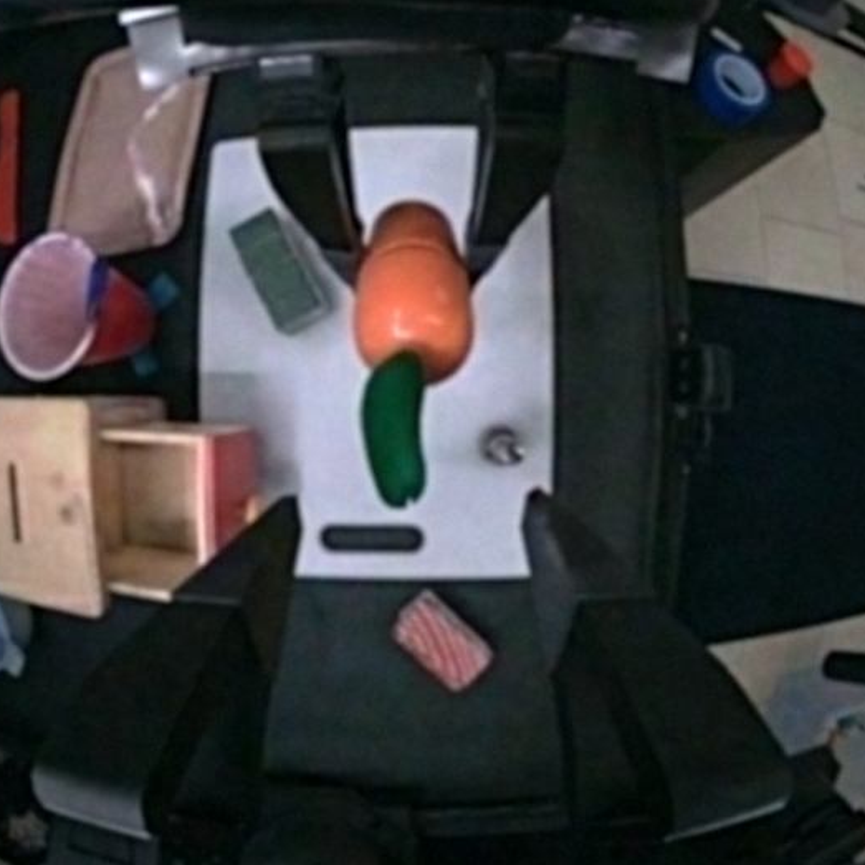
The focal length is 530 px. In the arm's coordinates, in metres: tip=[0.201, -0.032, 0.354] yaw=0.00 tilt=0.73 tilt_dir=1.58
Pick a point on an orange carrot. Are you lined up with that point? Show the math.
Orange carrot: at (404, 285)
Where the gripper would land if lowered straight down: (423, 428)
Gap right in the image ≈ -0.003 m
Gap up in the image ≈ 0.056 m
Image right, in the arm's axes = (cos(yaw), sin(yaw)) = (cos(0.00), sin(0.00)) = (1.000, 0.000)
Image up, in the arm's axes = (-sin(yaw), cos(yaw)) = (0.000, 1.000)
Move = gap right × image right + gap up × image up = -0.003 × (1.000, 0.000) + 0.056 × (0.000, 1.000) = (-0.003, 0.056) m
New position = tip + move = (0.201, -0.032) + (-0.003, 0.056) = (0.198, 0.024) m
Length of the move = √((-0.003)² + 0.056²) = 0.056 m
Lined up (within 0.02 m)? 0.056 ≥ 0.02, so no
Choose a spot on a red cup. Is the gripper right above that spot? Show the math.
Red cup: at (43, 278)
Where the gripper would land if lowered straight down: (423, 428)
Gap right in the image ≈ -0.278 m
Gap up in the image ≈ 0.115 m
Image right, in the arm's axes = (cos(yaw), sin(yaw)) = (cos(0.00), sin(0.00)) = (1.000, 0.000)
Image up, in the arm's axes = (-sin(yaw), cos(yaw)) = (0.000, 1.000)
Move = gap right × image right + gap up × image up = -0.278 × (1.000, 0.000) + 0.115 × (0.000, 1.000) = (-0.278, 0.115) m
New position = tip + move = (0.201, -0.032) + (-0.278, 0.115) = (-0.077, 0.083) m
Length of the move = √((-0.278)² + 0.115²) = 0.301 m
Lined up (within 0.02 m)? 0.301 ≥ 0.02, so no
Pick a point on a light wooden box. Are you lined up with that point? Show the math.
Light wooden box: at (38, 515)
Where the gripper would land if lowered straight down: (423, 428)
Gap right in the image ≈ -0.263 m
Gap up in the image ≈ -0.054 m
Image right, in the arm's axes = (cos(yaw), sin(yaw)) = (cos(0.00), sin(0.00)) = (1.000, 0.000)
Image up, in the arm's axes = (-sin(yaw), cos(yaw)) = (0.000, 1.000)
Move = gap right × image right + gap up × image up = -0.263 × (1.000, 0.000) + (-0.054) × (0.000, 1.000) = (-0.263, -0.054) m
New position = tip + move = (0.201, -0.032) + (-0.263, -0.054) = (-0.062, -0.086) m
Length of the move = √((-0.263)² + (-0.054)²) = 0.268 m
Lined up (within 0.02 m)? 0.268 ≥ 0.02, so no
